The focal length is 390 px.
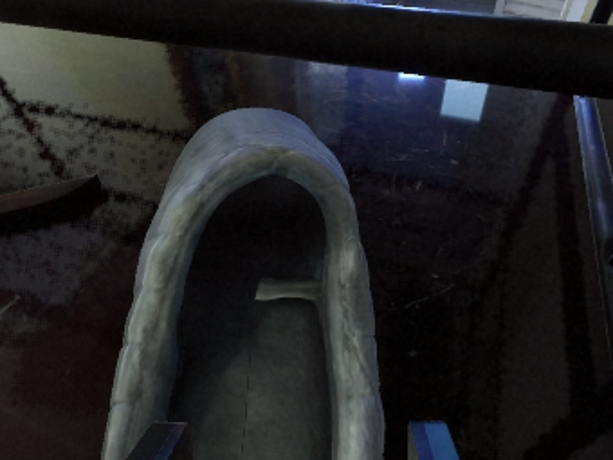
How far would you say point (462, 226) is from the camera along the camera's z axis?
23.4 cm

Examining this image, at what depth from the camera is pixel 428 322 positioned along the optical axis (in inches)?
7.63

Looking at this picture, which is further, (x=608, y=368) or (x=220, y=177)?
(x=608, y=368)

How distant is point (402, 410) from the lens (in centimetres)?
16.8

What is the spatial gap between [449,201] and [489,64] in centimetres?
18.5

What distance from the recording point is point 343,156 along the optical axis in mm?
292

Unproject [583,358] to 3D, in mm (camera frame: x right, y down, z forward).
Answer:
(132, 60, 173)

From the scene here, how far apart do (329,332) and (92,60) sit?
438 millimetres

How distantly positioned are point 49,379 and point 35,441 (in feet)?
0.086

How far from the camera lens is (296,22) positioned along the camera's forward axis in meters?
0.087

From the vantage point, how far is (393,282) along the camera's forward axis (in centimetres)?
21.2

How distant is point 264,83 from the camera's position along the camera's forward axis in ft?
1.244

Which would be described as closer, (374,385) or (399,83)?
(374,385)

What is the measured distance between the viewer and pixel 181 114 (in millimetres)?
350

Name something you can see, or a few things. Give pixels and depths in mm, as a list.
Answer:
- black shoe rack [462, 42]: 75 mm

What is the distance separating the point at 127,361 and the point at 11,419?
0.289ft

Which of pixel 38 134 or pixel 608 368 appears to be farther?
pixel 38 134

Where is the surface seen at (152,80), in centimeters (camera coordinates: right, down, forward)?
(-14.9, -15.0, 39.9)
